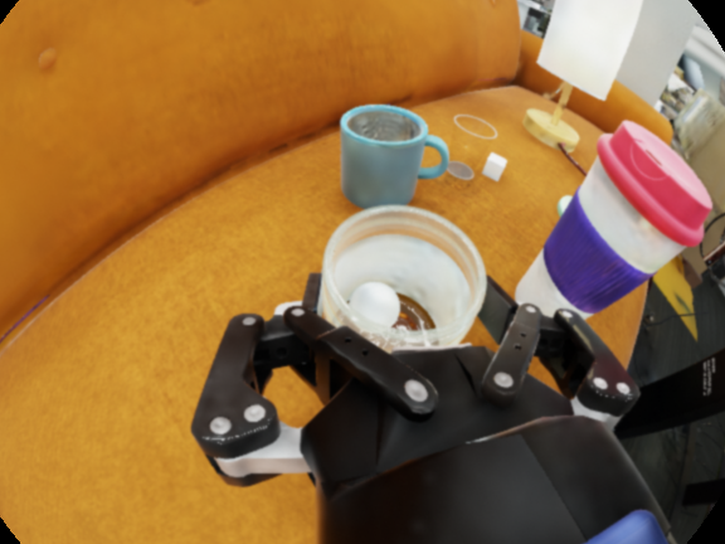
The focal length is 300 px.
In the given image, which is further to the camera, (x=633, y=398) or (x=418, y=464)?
(x=633, y=398)

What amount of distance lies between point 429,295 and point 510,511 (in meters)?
0.192

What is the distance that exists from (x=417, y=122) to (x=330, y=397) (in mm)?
259

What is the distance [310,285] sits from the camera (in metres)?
0.137

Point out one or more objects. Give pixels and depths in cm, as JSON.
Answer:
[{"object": "table lamp", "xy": [548, 125], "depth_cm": 43.1}, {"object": "white cup", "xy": [627, 256], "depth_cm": 12.8}, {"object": "pink lid", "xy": [647, 173], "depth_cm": 9.8}, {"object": "teal mug", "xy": [368, 178], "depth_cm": 26.1}]

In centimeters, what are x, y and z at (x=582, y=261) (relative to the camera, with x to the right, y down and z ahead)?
(14.5, -0.7, 15.9)

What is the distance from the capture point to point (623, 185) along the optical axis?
0.362ft

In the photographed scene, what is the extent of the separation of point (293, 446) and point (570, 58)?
0.556 meters

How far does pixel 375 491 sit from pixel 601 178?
0.192 metres

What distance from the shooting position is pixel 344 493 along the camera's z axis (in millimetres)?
44

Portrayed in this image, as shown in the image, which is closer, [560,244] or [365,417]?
[365,417]

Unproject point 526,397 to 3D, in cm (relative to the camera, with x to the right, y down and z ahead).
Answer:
(4.9, 3.7, 7.3)

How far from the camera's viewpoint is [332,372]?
92mm

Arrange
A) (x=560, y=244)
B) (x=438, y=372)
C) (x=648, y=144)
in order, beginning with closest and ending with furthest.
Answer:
(x=438, y=372) → (x=648, y=144) → (x=560, y=244)

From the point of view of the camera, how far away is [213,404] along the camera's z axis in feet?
0.218

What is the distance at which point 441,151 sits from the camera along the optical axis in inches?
9.90

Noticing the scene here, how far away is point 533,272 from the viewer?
0.223 m

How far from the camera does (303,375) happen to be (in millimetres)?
110
